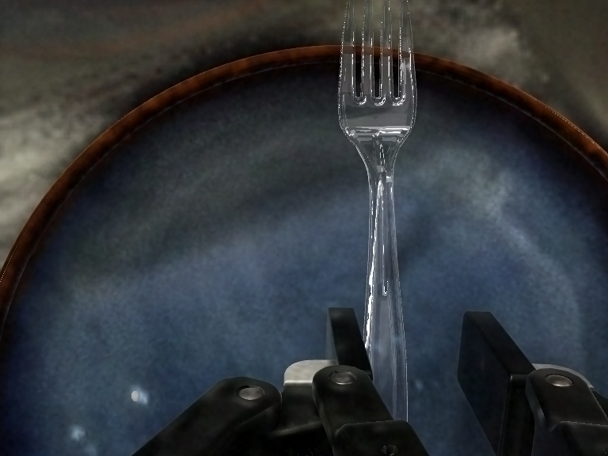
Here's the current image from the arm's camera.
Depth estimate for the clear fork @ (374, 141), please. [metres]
0.208 metres
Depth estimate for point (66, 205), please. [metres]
0.199 metres
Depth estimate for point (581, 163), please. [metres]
0.209 metres
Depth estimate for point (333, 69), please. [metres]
0.220 metres
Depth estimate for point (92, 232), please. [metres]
0.202 metres
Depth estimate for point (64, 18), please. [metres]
0.185 metres
